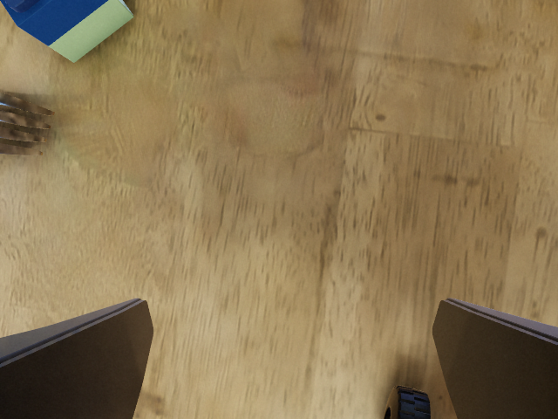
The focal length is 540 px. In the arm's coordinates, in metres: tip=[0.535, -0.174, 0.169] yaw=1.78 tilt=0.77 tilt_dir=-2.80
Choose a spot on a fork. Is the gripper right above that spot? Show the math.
Fork: at (9, 100)
Spot straight below the gripper: (315, 285)
Gap right in the picture ≈ -0.125 m
Gap up in the picture ≈ 0.075 m
Picture right, in the arm's axes = (cos(yaw), sin(yaw)) = (cos(1.78), sin(1.78)) = (-0.208, 0.978)
Picture up, in the arm's axes = (-sin(yaw), cos(yaw)) = (-0.978, -0.208)
Move = gap right · picture right + gap up · picture up = -0.125 · (-0.208, 0.978) + 0.075 · (-0.978, -0.208) = (-0.047, -0.138) m
Goal = tip + move = (0.535, -0.174) + (-0.047, -0.138) = (0.488, -0.312) m
Distance to move = √((-0.047)² + (-0.138)²) = 0.146 m
Lined up (within 0.02 m)? 0.146 ≥ 0.02, so no
